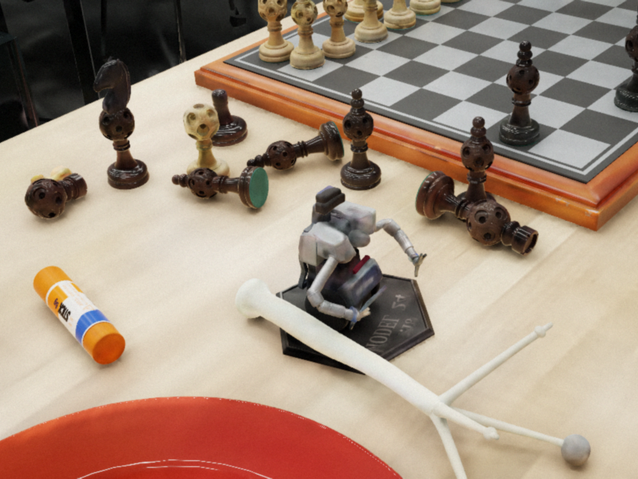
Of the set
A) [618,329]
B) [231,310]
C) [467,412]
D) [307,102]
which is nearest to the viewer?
[467,412]

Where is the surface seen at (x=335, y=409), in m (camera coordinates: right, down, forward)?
(0.008, 0.084, 0.439)

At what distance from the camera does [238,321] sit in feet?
1.639

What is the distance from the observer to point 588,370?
0.451m

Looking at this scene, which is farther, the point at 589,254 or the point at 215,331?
the point at 589,254

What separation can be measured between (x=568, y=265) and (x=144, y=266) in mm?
256

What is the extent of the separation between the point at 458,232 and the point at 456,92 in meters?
0.163

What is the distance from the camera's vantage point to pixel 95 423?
408mm

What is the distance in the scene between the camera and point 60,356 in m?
0.483

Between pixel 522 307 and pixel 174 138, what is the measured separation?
0.319 metres

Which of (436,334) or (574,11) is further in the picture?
(574,11)

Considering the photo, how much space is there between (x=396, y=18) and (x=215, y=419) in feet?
1.596

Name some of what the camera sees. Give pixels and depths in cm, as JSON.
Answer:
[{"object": "grey figurine", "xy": [375, 316], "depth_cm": 49.1}, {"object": "orange glue stick", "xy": [99, 340], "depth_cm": 46.4}]

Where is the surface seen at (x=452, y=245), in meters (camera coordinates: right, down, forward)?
(0.082, 0.004, 0.548)

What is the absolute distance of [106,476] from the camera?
0.392 meters

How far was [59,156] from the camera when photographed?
67.7 cm

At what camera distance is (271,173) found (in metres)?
0.636

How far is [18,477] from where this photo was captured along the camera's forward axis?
388mm
